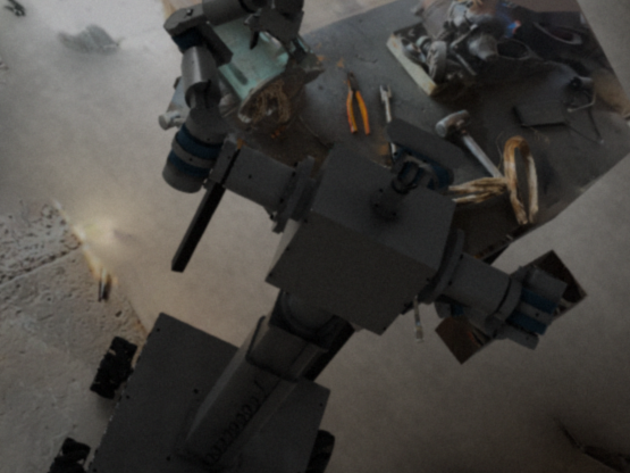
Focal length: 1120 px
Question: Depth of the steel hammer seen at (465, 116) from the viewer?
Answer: around 10.4 feet

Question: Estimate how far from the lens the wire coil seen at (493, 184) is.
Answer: around 10.0 feet

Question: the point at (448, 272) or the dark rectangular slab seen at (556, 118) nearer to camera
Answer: the point at (448, 272)

